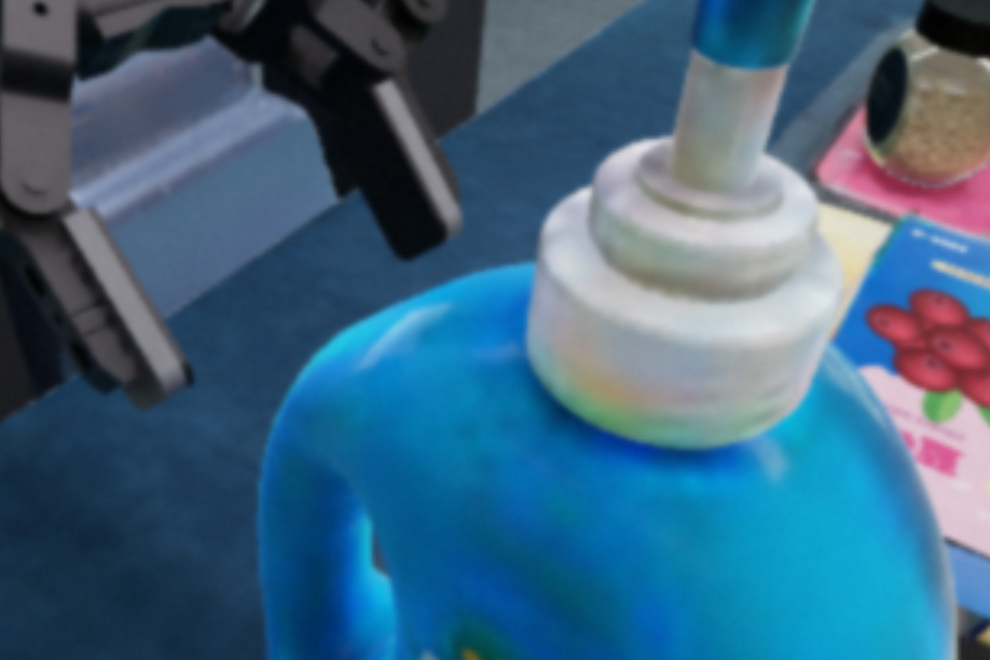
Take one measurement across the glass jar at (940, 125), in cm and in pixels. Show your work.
Actual size ≈ 7.5 cm
Edges: (927, 184), (957, 54)
Size in the image = sqrt((957 - 927)^2 + (184 - 54)^2) = 133 px
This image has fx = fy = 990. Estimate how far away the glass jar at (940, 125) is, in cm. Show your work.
Depth = focal length * actual size / size in the image = 990 * 7.5 / 133 = 55.8 cm
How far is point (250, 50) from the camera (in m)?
0.229
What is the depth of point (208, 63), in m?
0.699
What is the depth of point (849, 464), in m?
0.119
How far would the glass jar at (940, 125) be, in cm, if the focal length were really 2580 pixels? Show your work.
Depth = focal length * actual size / size in the image = 2580 * 7.5 / 133 = 145.5 cm
